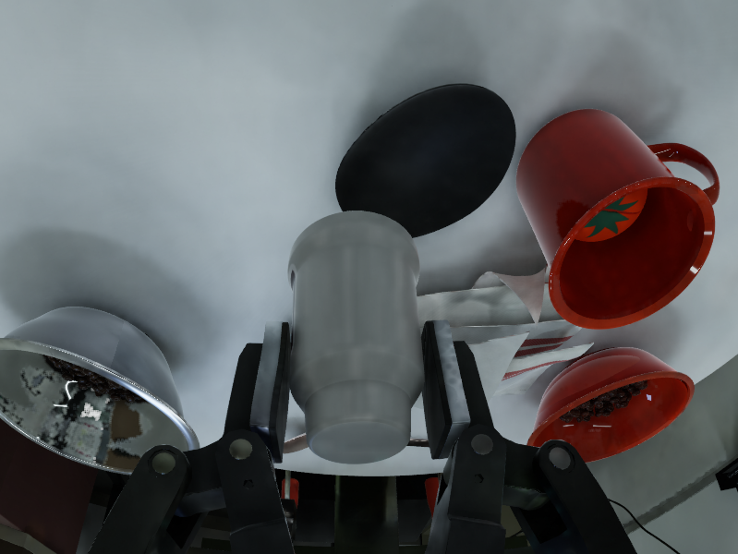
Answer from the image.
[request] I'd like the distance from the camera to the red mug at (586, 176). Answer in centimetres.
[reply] About 19.0 centimetres from the camera.
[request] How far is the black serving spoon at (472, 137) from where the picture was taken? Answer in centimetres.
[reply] It's about 21.5 centimetres away.
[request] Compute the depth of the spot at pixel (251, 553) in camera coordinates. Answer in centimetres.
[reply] 7.8 centimetres.
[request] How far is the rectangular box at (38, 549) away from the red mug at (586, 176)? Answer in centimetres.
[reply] The distance is about 205.6 centimetres.
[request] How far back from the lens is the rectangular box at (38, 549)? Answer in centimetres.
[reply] It's 126.7 centimetres away.
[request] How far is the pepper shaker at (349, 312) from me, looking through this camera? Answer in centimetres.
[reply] 12.1 centimetres.
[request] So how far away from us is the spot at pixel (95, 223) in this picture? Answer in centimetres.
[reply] 26.5 centimetres.
